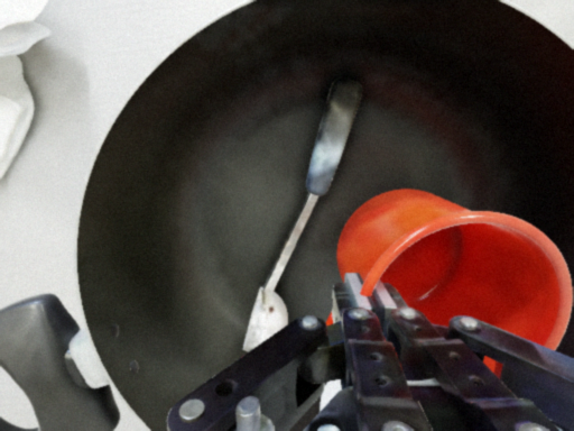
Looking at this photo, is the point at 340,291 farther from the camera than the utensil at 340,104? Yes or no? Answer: No.
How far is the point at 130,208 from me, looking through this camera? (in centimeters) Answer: 18.6 centimeters.
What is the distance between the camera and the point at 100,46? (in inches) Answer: 8.7 inches.
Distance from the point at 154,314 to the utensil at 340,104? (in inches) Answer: 6.7 inches.
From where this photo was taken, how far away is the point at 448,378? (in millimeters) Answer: 84 millimeters.
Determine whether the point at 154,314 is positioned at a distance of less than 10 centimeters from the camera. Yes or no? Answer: No.
